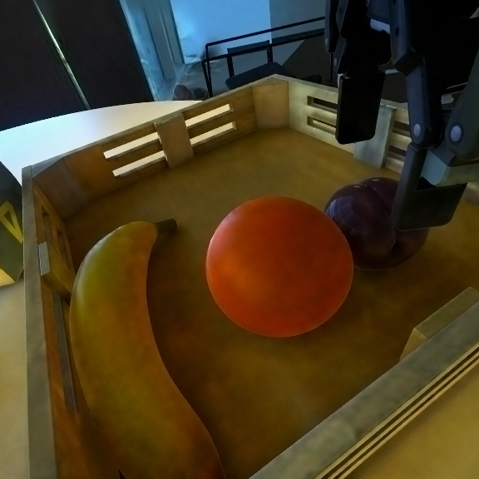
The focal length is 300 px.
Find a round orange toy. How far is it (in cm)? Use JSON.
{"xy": [266, 257], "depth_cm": 12.3}
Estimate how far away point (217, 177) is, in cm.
29.3
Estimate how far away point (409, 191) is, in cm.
11.1
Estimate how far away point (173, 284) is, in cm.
20.2
